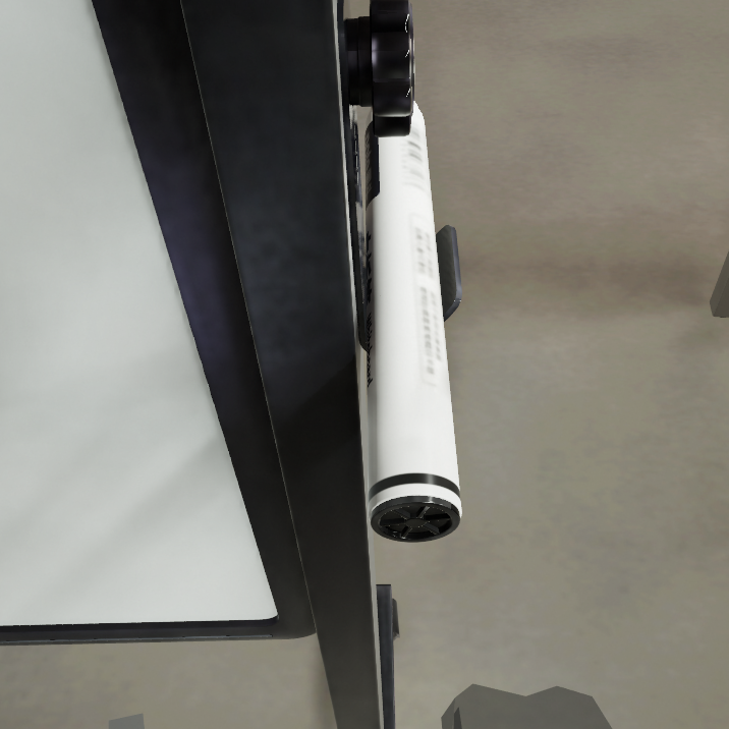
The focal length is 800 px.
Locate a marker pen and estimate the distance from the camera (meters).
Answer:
(396, 313), 0.152 meters

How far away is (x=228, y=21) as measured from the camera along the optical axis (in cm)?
10.3

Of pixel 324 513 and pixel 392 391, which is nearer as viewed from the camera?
pixel 392 391

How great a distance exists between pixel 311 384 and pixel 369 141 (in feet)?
0.211

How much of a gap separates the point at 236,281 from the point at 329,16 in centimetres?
6.6

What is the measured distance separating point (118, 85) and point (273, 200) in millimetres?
30

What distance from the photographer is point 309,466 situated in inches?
7.34

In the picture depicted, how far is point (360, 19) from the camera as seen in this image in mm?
125

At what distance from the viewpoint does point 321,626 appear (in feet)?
0.860

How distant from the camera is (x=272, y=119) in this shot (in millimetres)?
115

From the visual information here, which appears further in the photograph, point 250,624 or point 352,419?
point 250,624

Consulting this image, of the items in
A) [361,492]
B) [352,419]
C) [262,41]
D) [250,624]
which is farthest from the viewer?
[250,624]

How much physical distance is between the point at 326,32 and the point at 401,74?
0.019 m

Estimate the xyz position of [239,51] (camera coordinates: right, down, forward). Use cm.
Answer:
(-1.7, -4.2, 10.7)

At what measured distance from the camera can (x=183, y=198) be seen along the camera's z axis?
14.2cm

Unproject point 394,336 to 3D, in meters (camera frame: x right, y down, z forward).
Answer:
(0.006, -0.005, 0.148)

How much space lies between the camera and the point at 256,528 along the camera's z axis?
0.239 m

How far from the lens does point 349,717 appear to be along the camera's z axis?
340 millimetres
